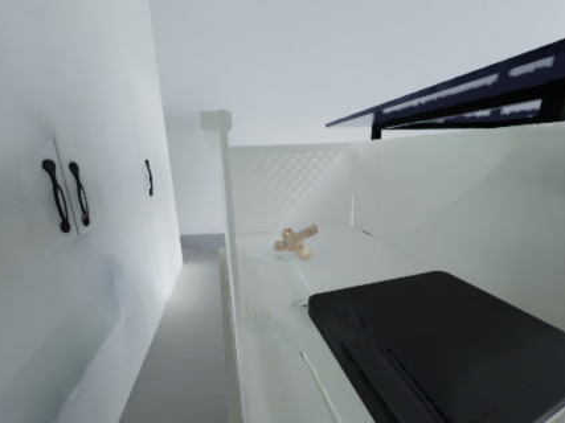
Question: Quick one: depth of the point at column 242, row 360?
Answer: approx. 0.101 m

Question: Let me check the distance from the black flat slab seen at column 463, row 331 to the point at column 511, row 282.
Answer: approx. 0.113 m

Question: Could you tell me how far apart the point at column 410, row 197 and the point at column 561, row 391 really are?
Answer: approx. 0.271 m

Question: Say the depth of the black flat slab seen at column 463, row 331.
Answer: approx. 0.213 m

Question: I want the depth gap: how far behind the point at column 561, row 391 is the point at column 480, row 179?
Answer: approx. 0.124 m

Question: If you measured from the camera, would the point at column 323, row 391 or the point at column 511, row 282 be closer?
Answer: the point at column 323, row 391

Question: Camera-to-point at column 260, row 381 range?
Answer: approx. 0.178 m

Question: How far do you reckon the point at column 323, row 391 is from the point at column 260, row 381?
Answer: approx. 0.050 m

